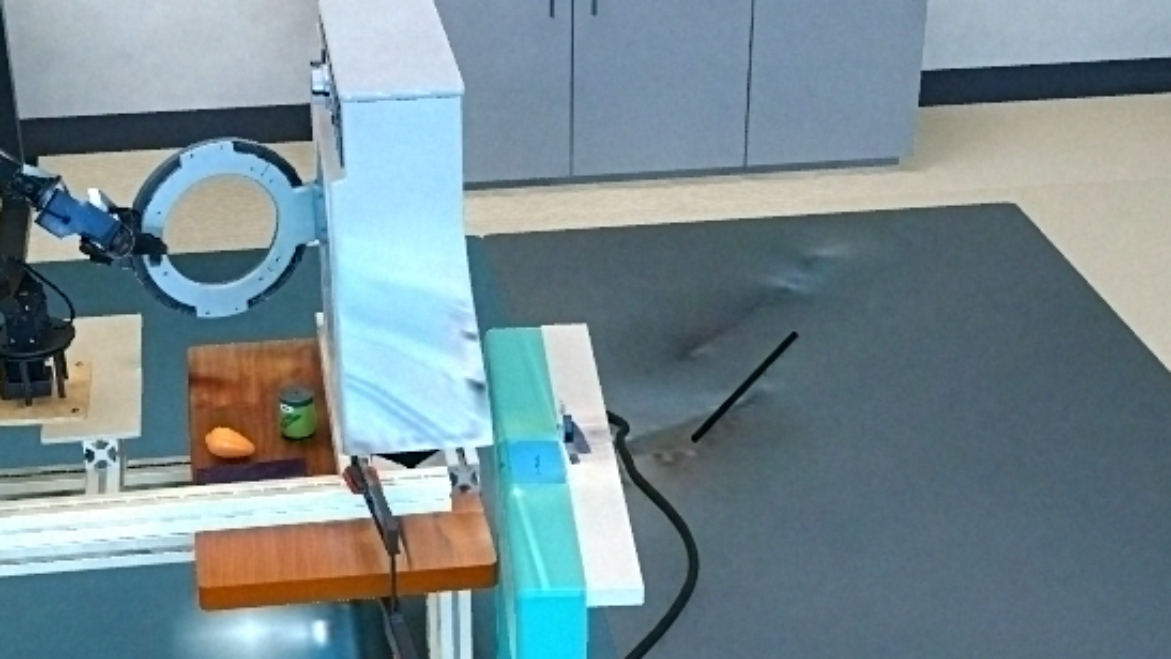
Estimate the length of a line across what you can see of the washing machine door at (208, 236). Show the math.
Actual size ≈ 23.1 cm
Edge pixels: (153, 297), (282, 158)
Apparent size = √((282 - 153)² + (297 - 158)²) = 190 px
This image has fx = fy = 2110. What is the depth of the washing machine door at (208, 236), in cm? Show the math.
Depth = focal length × actual size / apparent size = 2110 × 23.1 / 190 = 256.5 cm
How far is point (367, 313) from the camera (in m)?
2.339
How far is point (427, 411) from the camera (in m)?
2.410
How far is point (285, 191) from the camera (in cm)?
257.0
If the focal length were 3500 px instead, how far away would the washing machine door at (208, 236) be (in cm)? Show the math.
Depth = focal length × actual size / apparent size = 3500 × 23.1 / 190 = 425.5 cm
